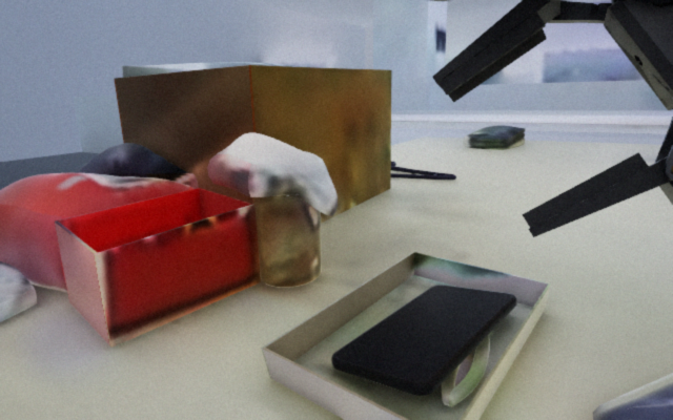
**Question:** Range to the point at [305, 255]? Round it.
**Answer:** approximately 46 centimetres

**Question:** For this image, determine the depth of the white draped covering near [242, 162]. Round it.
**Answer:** approximately 44 centimetres

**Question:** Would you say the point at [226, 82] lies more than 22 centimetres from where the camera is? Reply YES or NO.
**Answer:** YES

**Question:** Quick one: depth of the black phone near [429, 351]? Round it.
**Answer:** approximately 31 centimetres

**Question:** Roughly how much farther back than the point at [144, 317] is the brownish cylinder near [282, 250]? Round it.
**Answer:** approximately 7 centimetres

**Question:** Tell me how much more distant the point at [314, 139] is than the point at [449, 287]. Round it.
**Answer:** approximately 22 centimetres

